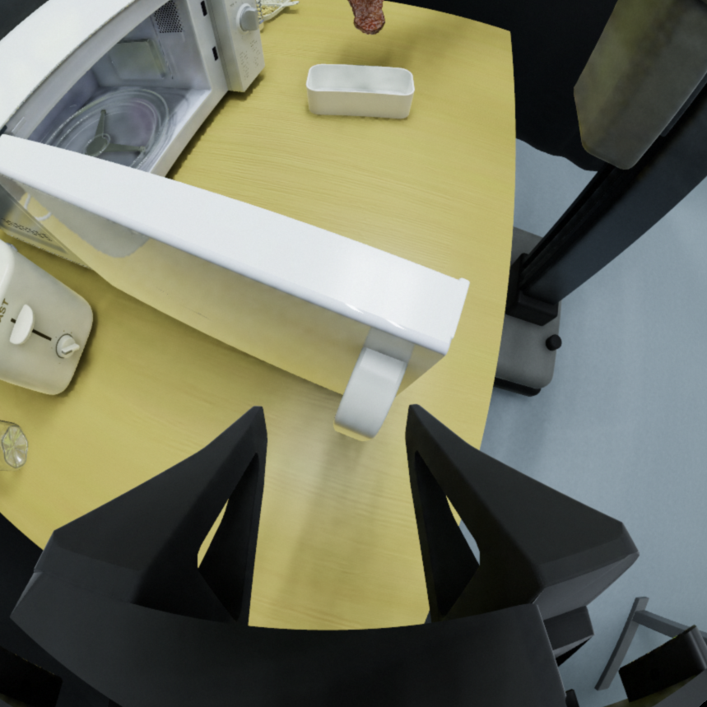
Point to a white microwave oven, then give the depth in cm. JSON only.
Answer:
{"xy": [143, 247], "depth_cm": 16.1}

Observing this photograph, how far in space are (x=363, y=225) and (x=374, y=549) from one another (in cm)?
35.9

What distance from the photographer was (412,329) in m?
0.14

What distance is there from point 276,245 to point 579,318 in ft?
4.32

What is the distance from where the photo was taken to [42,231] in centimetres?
30.6

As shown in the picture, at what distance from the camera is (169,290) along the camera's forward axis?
0.23 m

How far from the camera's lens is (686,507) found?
1.00 m

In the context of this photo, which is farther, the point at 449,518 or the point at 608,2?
the point at 608,2

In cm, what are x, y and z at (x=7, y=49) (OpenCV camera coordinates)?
(-41.3, -33.4, 19.2)

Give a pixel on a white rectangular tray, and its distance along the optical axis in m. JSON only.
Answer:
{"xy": [369, 84], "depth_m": 0.474}

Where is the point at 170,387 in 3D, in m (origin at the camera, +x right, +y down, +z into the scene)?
(-0.196, 0.042, 0.373)

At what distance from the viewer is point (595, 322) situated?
1.16 meters

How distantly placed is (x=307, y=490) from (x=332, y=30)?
0.79 metres

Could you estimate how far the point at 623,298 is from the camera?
118.9 cm

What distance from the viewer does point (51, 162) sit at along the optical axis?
5.91 inches

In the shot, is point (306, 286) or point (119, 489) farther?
point (119, 489)

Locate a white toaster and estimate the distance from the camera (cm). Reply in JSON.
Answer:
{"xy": [48, 337], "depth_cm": 30.0}

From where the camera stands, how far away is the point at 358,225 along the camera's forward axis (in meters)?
0.43

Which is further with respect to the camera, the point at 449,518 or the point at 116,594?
the point at 449,518

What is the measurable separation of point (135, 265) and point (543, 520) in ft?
0.81
